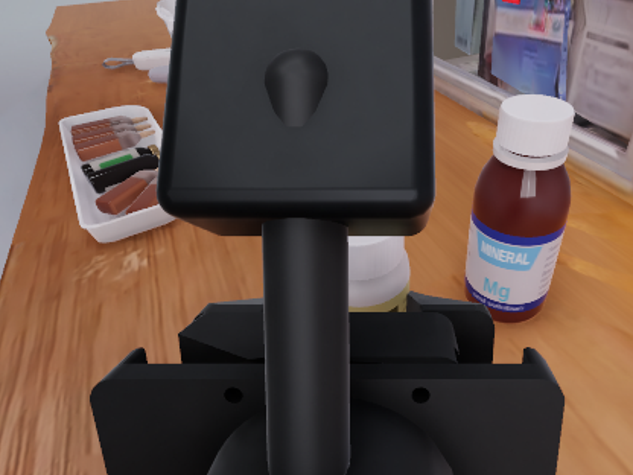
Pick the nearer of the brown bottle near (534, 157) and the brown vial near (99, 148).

The brown bottle, I think.

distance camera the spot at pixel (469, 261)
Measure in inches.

8.5 inches or so.

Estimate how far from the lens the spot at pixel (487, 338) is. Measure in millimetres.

Estimated at 116 millimetres.

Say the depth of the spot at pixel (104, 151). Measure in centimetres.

Somewhere near 42.5 centimetres.

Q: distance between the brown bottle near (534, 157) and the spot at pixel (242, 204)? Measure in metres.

~0.145 metres

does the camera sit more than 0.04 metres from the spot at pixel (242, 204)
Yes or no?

Yes.

